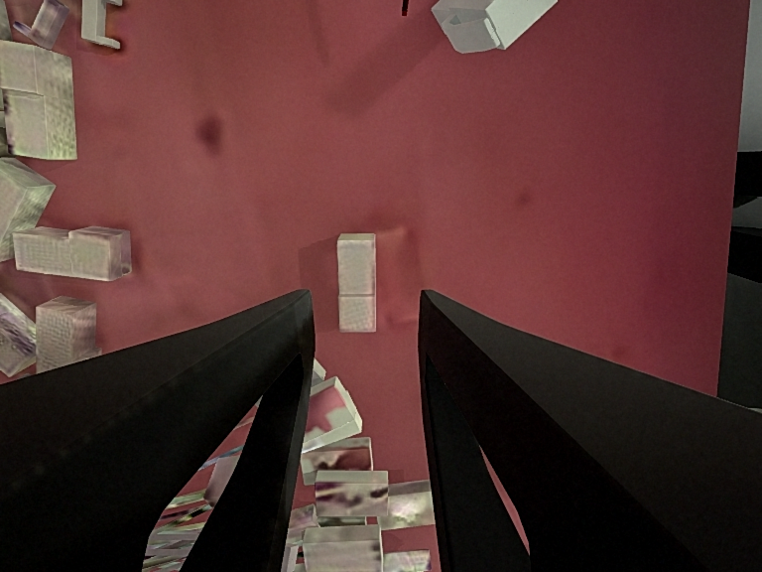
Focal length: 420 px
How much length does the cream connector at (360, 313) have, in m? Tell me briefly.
About 0.026 m.

